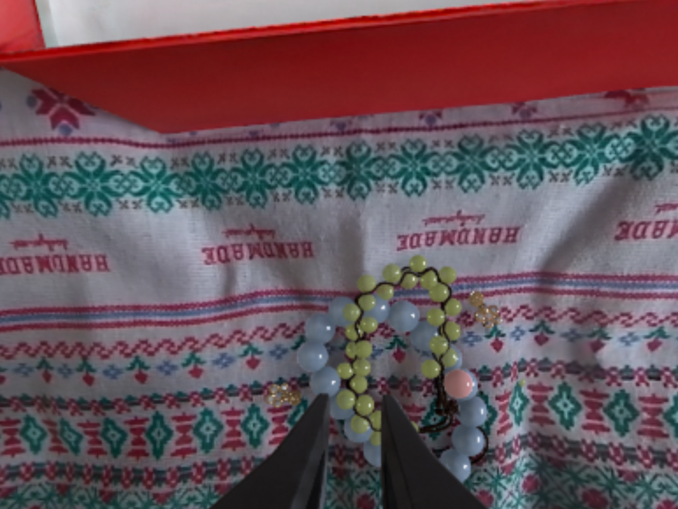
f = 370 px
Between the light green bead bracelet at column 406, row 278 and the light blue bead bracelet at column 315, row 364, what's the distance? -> about 0.045 m
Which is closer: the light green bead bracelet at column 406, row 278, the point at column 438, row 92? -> the point at column 438, row 92
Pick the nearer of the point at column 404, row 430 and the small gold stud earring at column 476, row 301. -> the point at column 404, row 430
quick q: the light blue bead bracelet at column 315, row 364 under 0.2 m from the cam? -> yep
